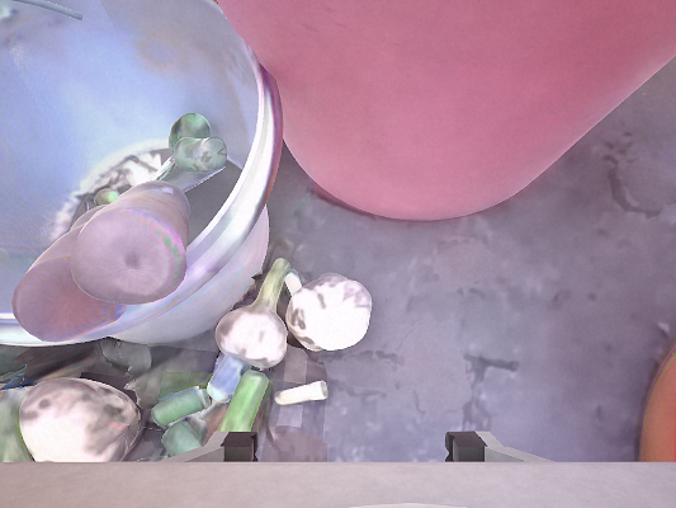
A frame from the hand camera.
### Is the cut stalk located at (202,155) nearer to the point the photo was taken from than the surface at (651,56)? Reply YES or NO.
NO.

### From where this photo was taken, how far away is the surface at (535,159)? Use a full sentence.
Along the camera's viewing axis, the surface at (535,159) is 9.9 in out.

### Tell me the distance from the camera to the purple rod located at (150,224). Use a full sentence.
The purple rod located at (150,224) lies at roughly 4.8 in from the camera.

